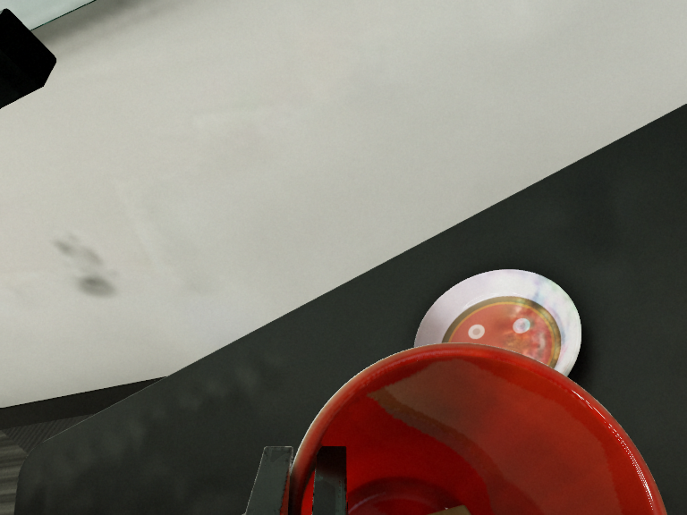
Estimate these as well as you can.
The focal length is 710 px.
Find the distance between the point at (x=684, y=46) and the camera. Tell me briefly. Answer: About 80.7 cm from the camera.
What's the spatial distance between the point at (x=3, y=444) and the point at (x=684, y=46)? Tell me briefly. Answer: That's roughly 180.5 cm.
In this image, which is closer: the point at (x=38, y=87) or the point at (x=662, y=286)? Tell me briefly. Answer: Pretty sure it's the point at (x=38, y=87).
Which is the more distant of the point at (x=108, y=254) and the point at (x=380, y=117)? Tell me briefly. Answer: The point at (x=108, y=254).
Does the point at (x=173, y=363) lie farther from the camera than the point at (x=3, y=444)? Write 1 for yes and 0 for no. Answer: 0
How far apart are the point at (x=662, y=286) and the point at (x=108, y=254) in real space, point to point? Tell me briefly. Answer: It comes to 102.7 cm.
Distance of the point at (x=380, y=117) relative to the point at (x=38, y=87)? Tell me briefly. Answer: Around 67.8 cm, point to point.
